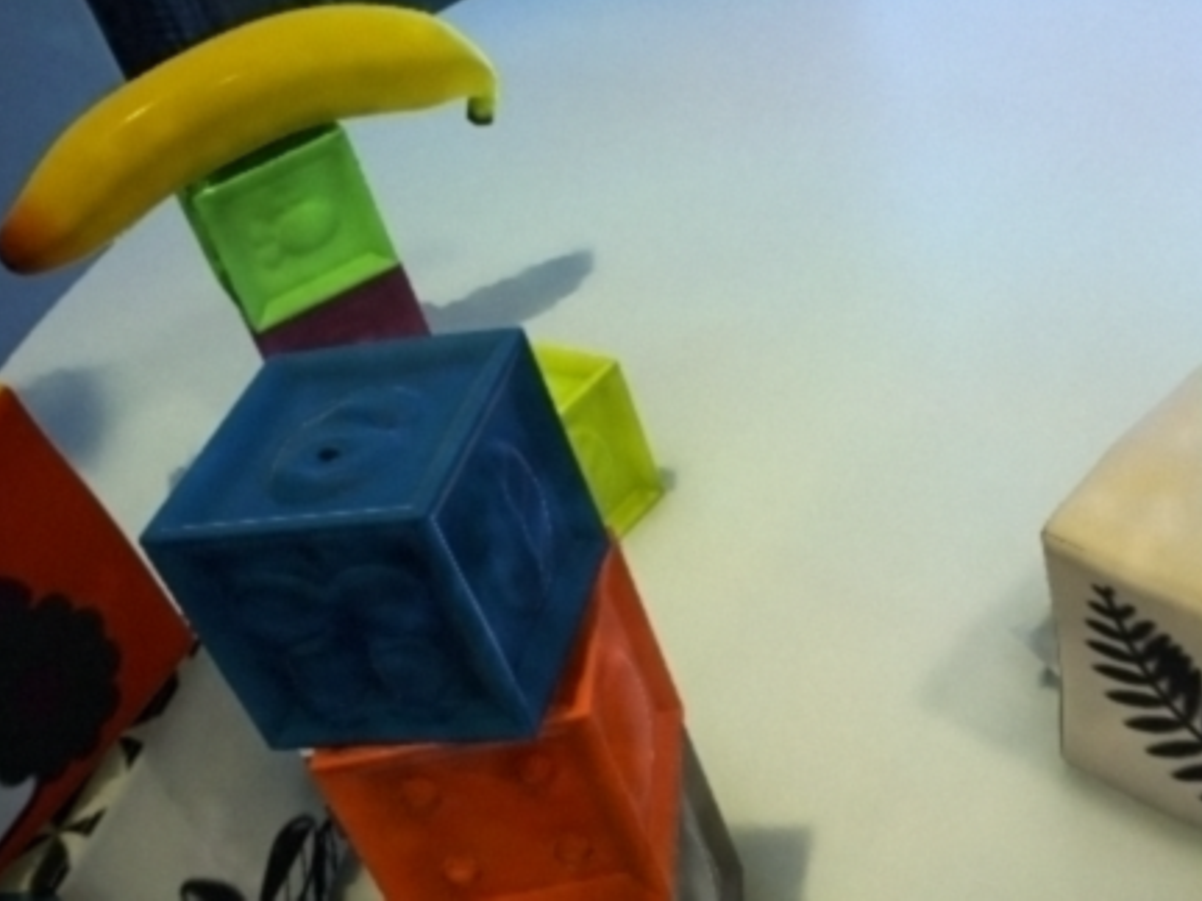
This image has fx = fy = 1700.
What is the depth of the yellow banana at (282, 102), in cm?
54.5
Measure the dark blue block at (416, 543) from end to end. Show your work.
Physical size ≈ 8.4 cm
Endpoints: (159, 573), (603, 523)
Apparent size = √((603 - 159)² + (573 - 523)²) = 447 px
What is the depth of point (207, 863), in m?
0.382
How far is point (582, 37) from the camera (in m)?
0.877
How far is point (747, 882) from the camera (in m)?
0.403
